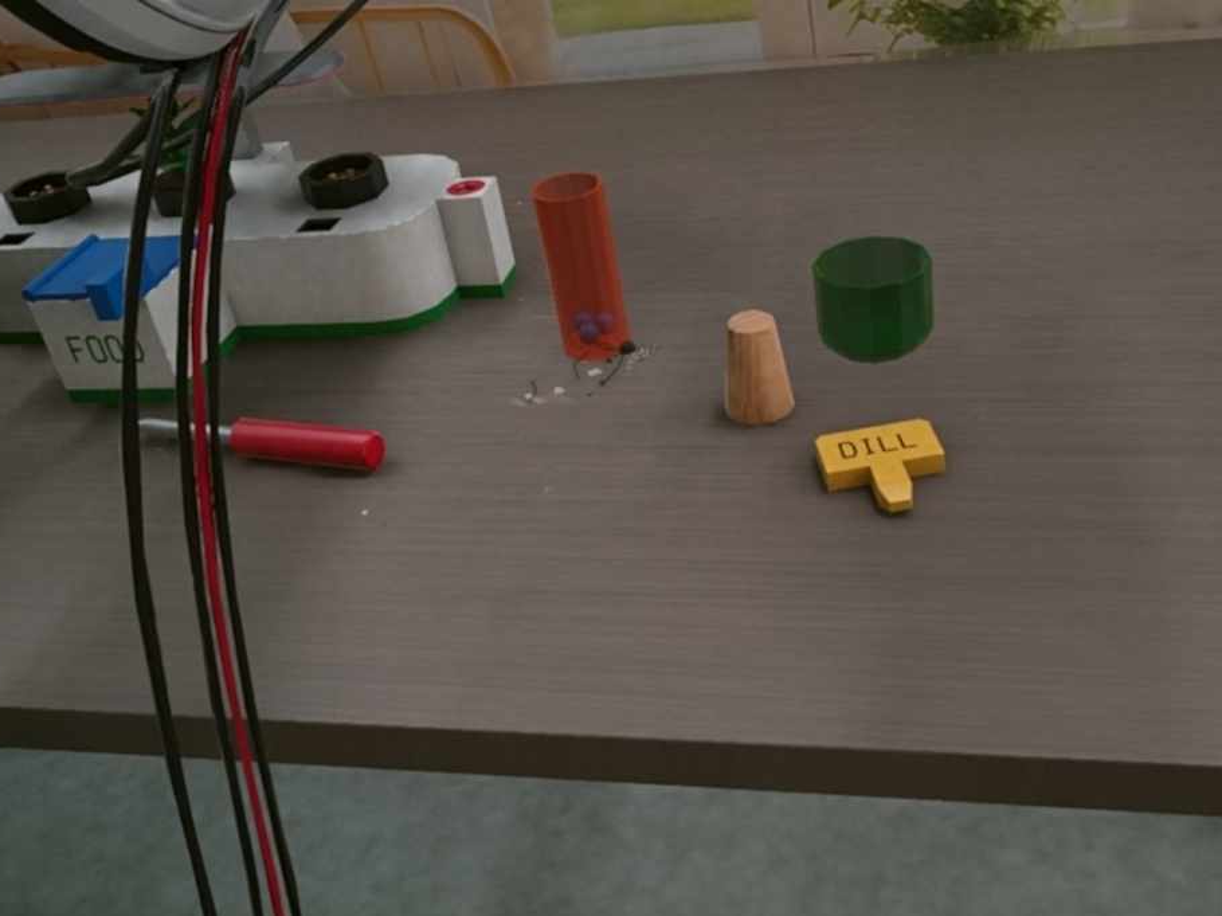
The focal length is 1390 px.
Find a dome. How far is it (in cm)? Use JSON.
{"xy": [869, 305], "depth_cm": 67.0}
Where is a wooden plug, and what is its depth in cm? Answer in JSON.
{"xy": [748, 399], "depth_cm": 65.8}
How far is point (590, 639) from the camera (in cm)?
55.2
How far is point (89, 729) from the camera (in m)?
0.565
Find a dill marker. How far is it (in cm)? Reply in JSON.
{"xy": [858, 451], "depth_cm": 61.6}
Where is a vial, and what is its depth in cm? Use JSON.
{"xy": [579, 245], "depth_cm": 70.1}
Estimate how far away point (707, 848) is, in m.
1.408
